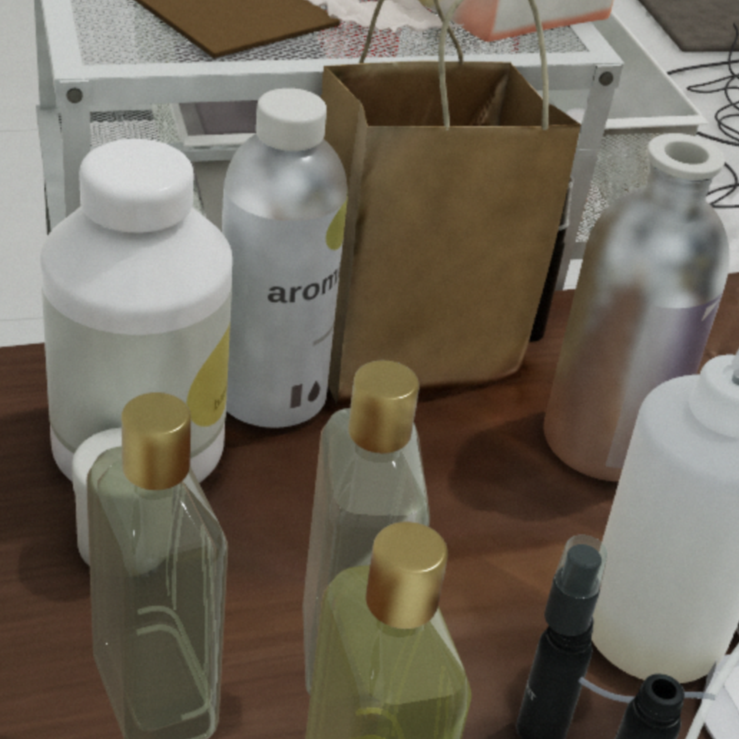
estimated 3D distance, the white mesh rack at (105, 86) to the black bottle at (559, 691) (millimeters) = 402
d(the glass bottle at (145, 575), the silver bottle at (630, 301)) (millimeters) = 301
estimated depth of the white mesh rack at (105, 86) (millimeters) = 753
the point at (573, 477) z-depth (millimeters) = 784
